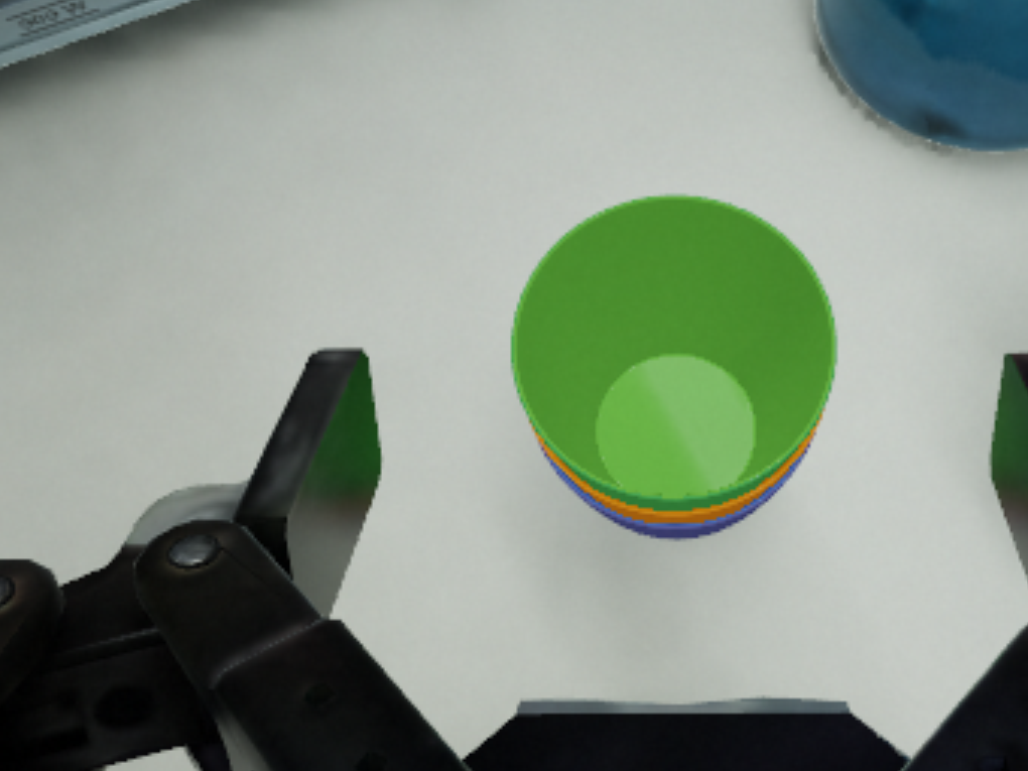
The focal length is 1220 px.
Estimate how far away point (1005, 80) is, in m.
0.405
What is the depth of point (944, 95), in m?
0.416
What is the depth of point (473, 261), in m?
0.424
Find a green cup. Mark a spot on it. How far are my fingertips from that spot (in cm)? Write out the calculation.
Where the fingertips would meet: at (680, 359), depth ≈ 18.1 cm
Green cup: at (721, 379), depth ≈ 37.0 cm
Forward = object depth - fingertip depth = 37.0 - 18.1 = 18.9 cm
Right of the fingertips ≈ 1.3 cm
Down from the fingertips ≈ 1.9 cm
Total distance = √(forward² + right² + down²) = √(18.9² + 1.3² + 1.9²) = 19.0 cm
